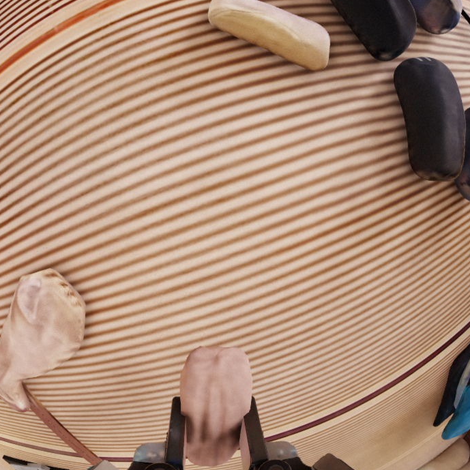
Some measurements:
approach-axis distance from the gripper tips to the black folded garment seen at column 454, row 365 (cm) = 6
the pale pink loose sock seen at column 31, row 331 target offset from fingertips (cm; positive means right and up and forward) = -13, 0, 5
TCP to the charcoal rolled socks seen at column 421, row 112 along tool axis (cm) = 3
gripper-frame in-plane fingertip move to the black folded garment (cm; count right and up as positive) = 33, -11
